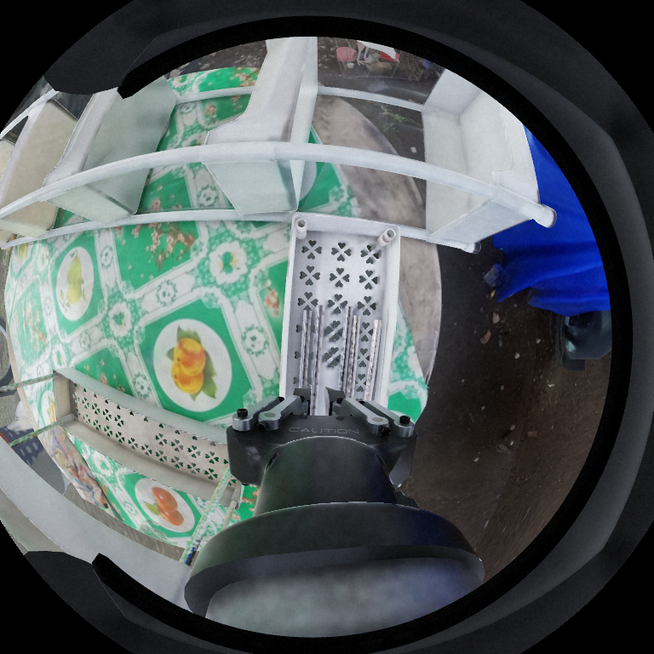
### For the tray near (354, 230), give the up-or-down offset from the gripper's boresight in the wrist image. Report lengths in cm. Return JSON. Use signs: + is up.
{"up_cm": 14.9}

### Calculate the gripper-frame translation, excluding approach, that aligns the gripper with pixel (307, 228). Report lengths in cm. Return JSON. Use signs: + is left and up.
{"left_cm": 0.9, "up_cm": 15.2}

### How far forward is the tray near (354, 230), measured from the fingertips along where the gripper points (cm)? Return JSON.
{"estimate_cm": 1.8}

